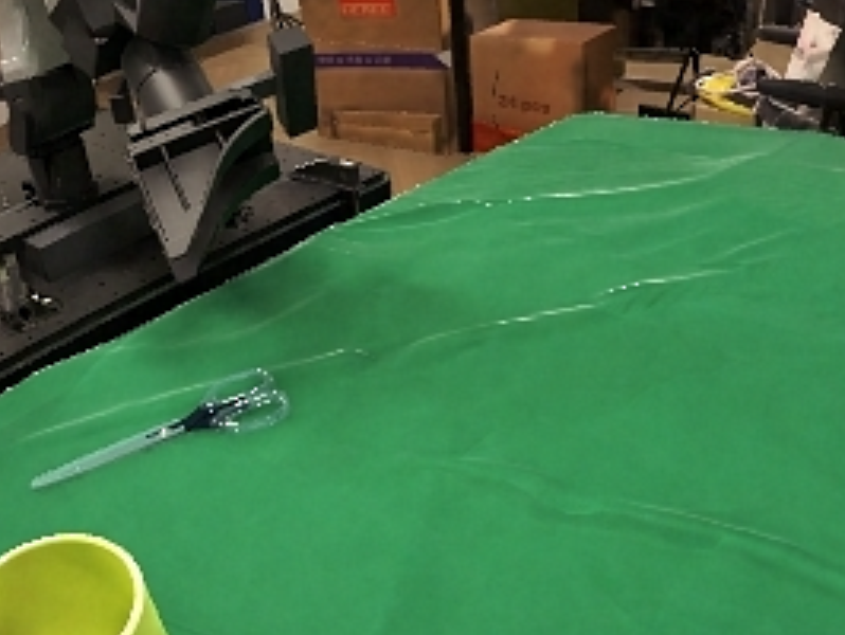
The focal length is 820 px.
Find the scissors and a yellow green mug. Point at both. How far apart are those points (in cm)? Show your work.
Scissors: pixel (192, 420), depth ≈ 54.6 cm
Yellow green mug: pixel (90, 617), depth ≈ 36.7 cm
Difference in the image plane ≈ 8.4 cm
Depth difference = 54.6 − 36.7 = 17.9 cm
Distance = √(difference in the image plane² + depth difference²) = √(8.4² + 17.9²) = 19.8 cm
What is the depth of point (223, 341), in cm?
63.2
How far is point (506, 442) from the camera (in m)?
0.510
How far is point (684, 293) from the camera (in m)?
0.630
